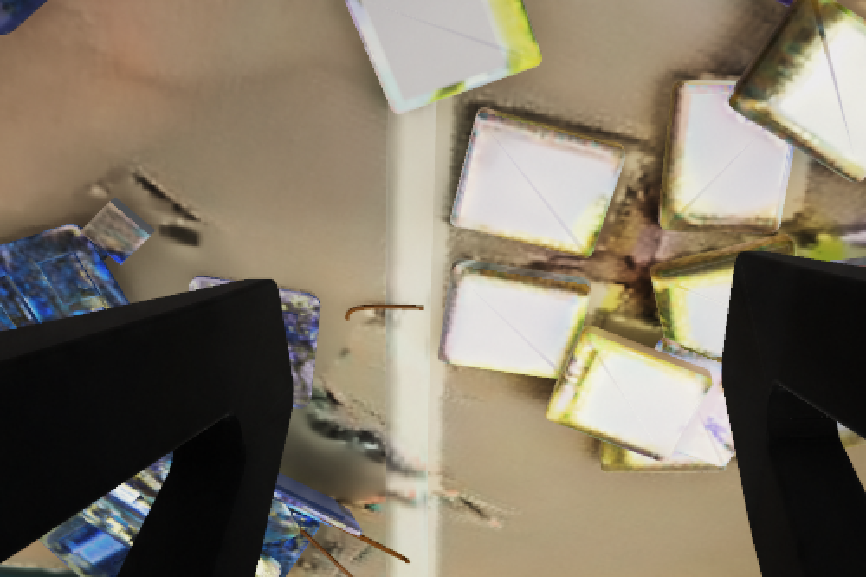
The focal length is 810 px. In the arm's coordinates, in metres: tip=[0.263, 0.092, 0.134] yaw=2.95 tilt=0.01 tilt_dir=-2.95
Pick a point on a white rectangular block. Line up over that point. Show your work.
White rectangular block: at (491, 309)
Going straight down, the gripper lands at: (508, 85)
Error right in the picture ≈ -0.004 m
Error up in the picture ≈ -0.050 m
Picture right, in the arm's axes = (cos(yaw), sin(yaw)) = (cos(2.95), sin(2.95)) = (-0.982, 0.190)
Picture up, in the arm's axes = (-sin(yaw), cos(yaw)) = (-0.190, -0.982)
Move = error right × picture right + error up × picture up = -0.004 × (-0.982, 0.190) + (-0.050) × (-0.190, -0.982) = (0.013, 0.048) m
New position = tip + move = (0.263, 0.092) + (0.013, 0.048) = (0.276, 0.140) m
Length of the move = √(0.013² + 0.048²) = 0.050 m
Already lined up (within 0.02 m)? 0.050 ≥ 0.02, so no
